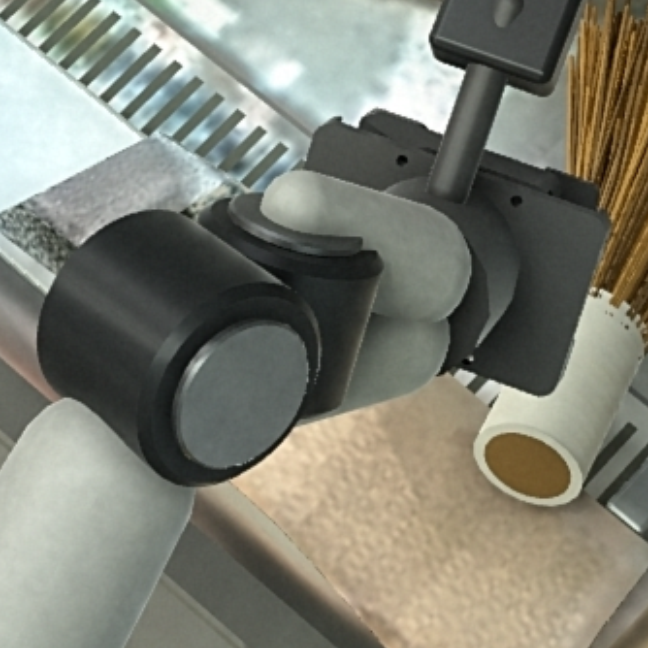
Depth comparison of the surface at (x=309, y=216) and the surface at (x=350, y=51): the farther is the surface at (x=350, y=51).
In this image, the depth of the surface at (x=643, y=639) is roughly 1.25 meters.
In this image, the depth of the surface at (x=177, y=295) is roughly 0.89 meters.
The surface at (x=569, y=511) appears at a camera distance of 1.28 meters.
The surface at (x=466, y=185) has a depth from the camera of 1.03 meters.
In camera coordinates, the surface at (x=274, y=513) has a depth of 1.28 meters.
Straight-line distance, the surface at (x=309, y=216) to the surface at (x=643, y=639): 0.36 meters.
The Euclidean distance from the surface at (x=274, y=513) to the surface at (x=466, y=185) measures 0.29 meters.
